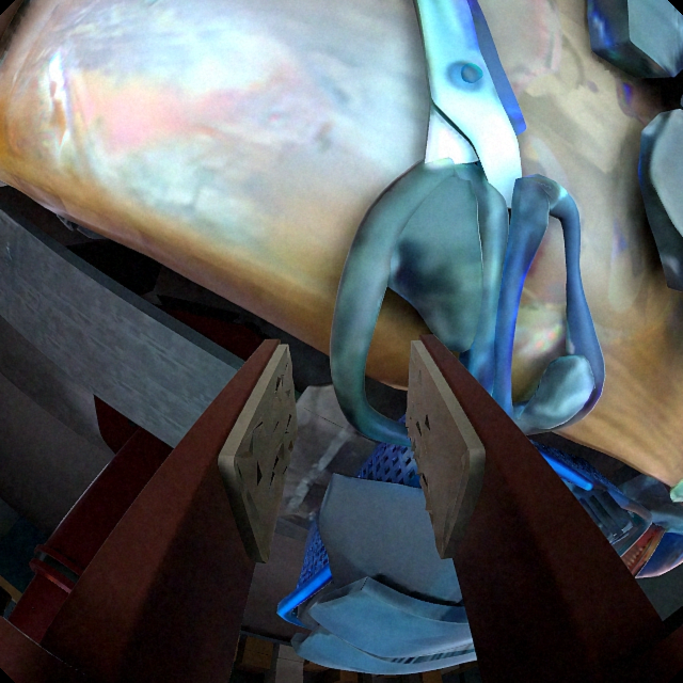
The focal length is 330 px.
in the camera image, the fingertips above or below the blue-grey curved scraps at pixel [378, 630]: above
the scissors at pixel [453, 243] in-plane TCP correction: right by 2.5 centimeters, up by 3.2 centimeters
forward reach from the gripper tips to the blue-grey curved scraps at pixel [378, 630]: 4.2 centimeters
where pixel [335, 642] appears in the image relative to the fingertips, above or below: below
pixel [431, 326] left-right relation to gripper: right
